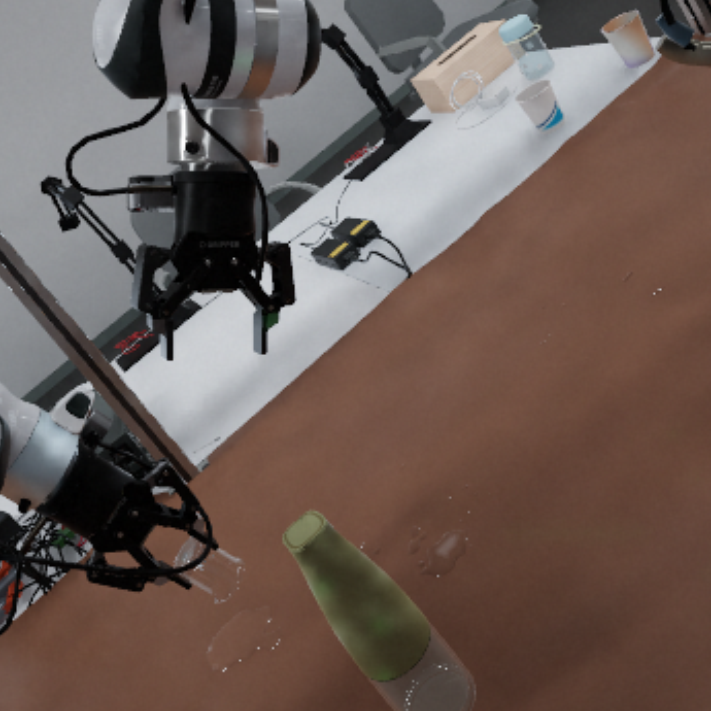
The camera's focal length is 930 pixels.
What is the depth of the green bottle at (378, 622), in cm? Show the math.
Actual span ≈ 6.9 cm
Opposite edges: (346, 648), (409, 597)
Apparent span = √((409 − 346)² + (648 − 597)²) = 81 px
Depth = focal length × actual span / apparent span = 930 × 6.9 / 81 = 79.2 cm
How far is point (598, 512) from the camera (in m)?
0.911
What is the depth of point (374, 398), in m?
1.339
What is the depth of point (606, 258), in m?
1.267
